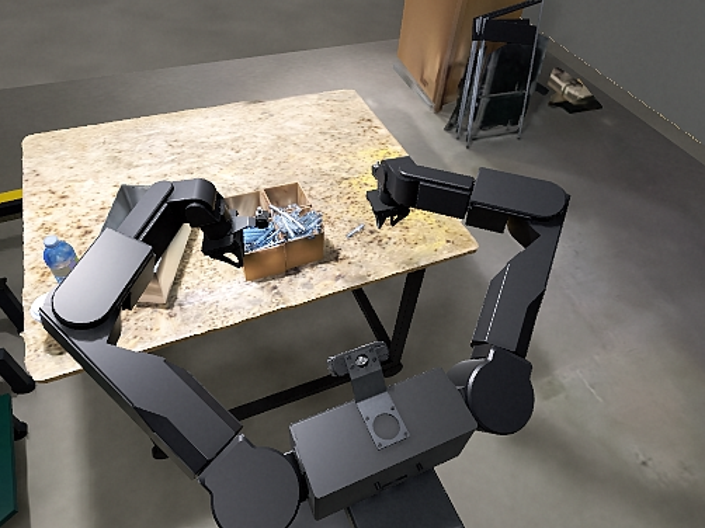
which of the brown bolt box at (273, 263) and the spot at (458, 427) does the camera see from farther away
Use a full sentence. Given the brown bolt box at (273, 263) and the spot at (458, 427), the farther one from the lens is the brown bolt box at (273, 263).
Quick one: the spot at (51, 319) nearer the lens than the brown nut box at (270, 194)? yes
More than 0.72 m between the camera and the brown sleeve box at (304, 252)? yes
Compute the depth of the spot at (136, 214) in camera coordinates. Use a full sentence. In this image, the depth of the spot at (136, 214) is roughly 0.828 m.
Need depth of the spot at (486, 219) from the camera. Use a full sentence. Along the camera's viewing axis, the spot at (486, 219) is 0.936 m out.
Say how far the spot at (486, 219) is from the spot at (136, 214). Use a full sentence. The distance of the spot at (486, 219) from the spot at (136, 214) is about 0.634 m.
